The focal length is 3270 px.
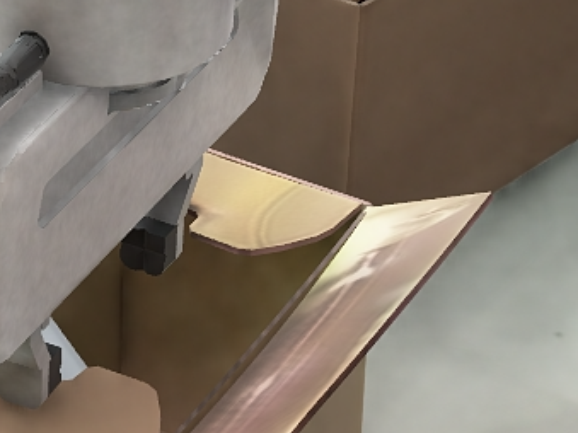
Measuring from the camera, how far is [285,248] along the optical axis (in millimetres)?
1178

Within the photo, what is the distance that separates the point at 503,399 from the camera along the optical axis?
135.1cm

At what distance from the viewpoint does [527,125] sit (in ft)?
4.842

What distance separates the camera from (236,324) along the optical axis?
1.261 m

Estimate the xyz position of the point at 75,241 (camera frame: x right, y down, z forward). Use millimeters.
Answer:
(-68, 8, 1044)

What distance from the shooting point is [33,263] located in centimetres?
101.8

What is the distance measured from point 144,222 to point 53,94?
0.450 ft

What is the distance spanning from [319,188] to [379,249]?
5.6cm

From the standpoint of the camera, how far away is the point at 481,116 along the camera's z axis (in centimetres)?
144.0

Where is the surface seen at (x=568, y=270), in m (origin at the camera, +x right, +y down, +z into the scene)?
(0.122, 0.024, 1.435)

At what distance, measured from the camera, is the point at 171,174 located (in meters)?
1.103

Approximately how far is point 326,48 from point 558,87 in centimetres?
17.5

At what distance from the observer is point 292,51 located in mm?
1356

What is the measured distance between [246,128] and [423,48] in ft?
0.271

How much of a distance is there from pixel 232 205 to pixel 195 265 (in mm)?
66

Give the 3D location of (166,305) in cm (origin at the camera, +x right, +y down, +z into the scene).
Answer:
(-4.8, 3.5, 127.6)

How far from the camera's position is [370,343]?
109.4 cm

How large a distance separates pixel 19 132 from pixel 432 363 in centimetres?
40.7
